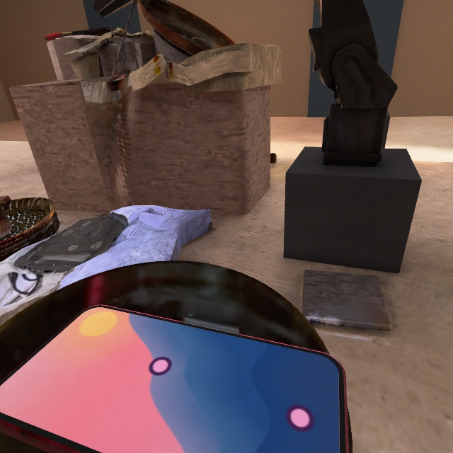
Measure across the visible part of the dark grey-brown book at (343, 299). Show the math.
True size ≈ 8.1 cm
Edges: (303, 296), (385, 303)
Apparent size = √((385 − 303)² + (303 − 296)²) = 82 px
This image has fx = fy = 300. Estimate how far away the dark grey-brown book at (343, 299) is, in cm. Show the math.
Distance = focal length × true size / apparent size = 300 × 8.1 / 82 = 29.6 cm
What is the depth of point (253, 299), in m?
0.205
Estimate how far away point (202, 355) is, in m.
0.150
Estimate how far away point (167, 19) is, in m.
0.552
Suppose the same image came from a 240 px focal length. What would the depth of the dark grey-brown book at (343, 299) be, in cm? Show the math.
Distance = focal length × true size / apparent size = 240 × 8.1 / 82 = 23.7 cm
